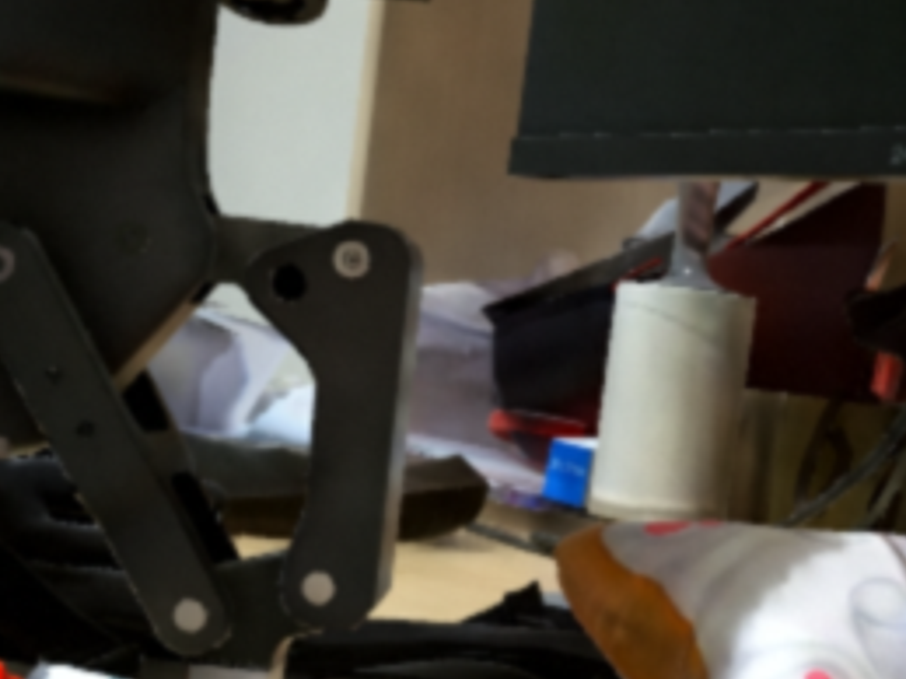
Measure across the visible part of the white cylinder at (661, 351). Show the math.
Physical size ≈ 6.6 cm
Edge pixels: (609, 345), (747, 363)
Size in the image = sqrt((747 - 609)^2 + (363 - 345)^2) = 139 px
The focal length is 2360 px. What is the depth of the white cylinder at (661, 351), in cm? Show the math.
Depth = focal length * physical size / size in the image = 2360 * 6.6 / 139 = 112.1 cm
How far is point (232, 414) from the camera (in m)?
1.13
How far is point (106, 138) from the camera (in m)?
0.34
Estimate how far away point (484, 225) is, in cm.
139.9
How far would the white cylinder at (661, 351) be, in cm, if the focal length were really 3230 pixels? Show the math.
Depth = focal length * physical size / size in the image = 3230 * 6.6 / 139 = 153.4 cm
